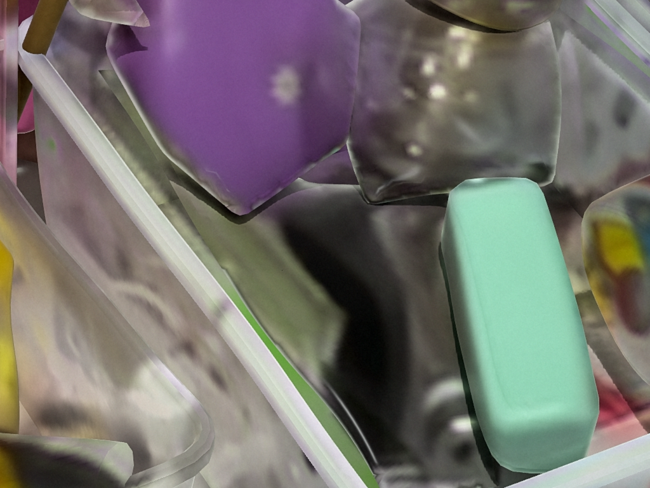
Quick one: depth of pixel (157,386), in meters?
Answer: about 0.435 m
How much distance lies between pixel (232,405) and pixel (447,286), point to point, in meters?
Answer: about 0.065 m
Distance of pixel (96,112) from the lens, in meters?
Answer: about 0.552 m
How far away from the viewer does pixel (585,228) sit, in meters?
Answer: about 0.524 m
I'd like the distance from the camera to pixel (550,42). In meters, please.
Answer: about 0.552 m
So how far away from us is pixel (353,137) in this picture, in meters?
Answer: about 0.537 m
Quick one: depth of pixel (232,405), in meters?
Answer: about 0.476 m
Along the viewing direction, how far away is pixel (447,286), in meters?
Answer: about 0.508 m
